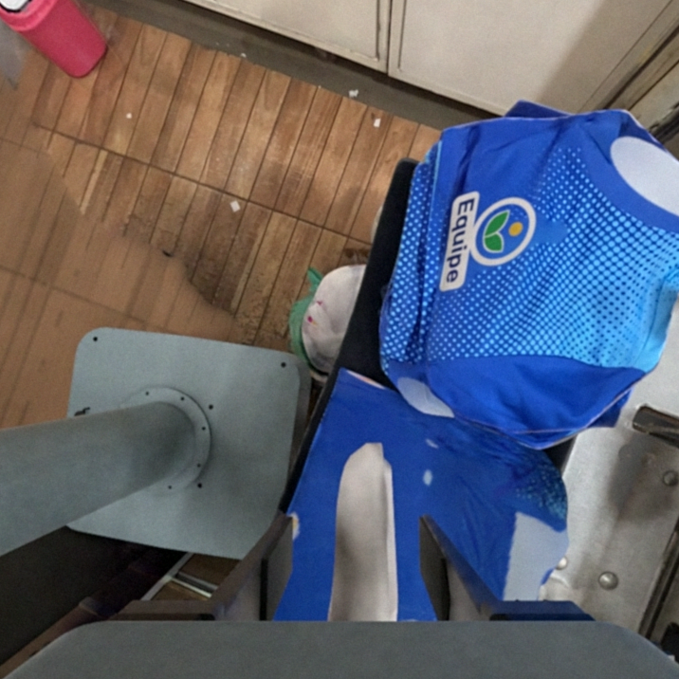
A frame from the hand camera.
Query: Which has the larger depth value, the folded jersey at (395, 309) or the long white panel at (359, 591)?
A) the folded jersey
B) the long white panel
Result: A)
Query: Ranking point (588, 333) and point (89, 519) by distance from the camera, which comes out farther?
A) point (588, 333)
B) point (89, 519)
Result: B)
Query: camera distance: point (338, 276) less than point (472, 155)?
A) No
B) Yes
Result: A)
Query: What is the depth value of point (152, 562)?
A) 14.8 inches
B) 6.9 inches
C) 31.5 inches
Result: C)
Query: What's the depth to point (340, 373)?
A) 15.1 inches
B) 7.6 inches
C) 1.9 inches
D) 3.8 inches
Result: A)
Query: Distance of point (552, 256) from the lens?
A) 25.1 inches
B) 11.4 inches
Result: B)
Query: What is the direct line distance between the folded jersey at (395, 309) and point (588, 333)?
A) 23.5 inches
B) 10.1 inches
C) 15.4 inches
D) 6.7 inches
Result: D)
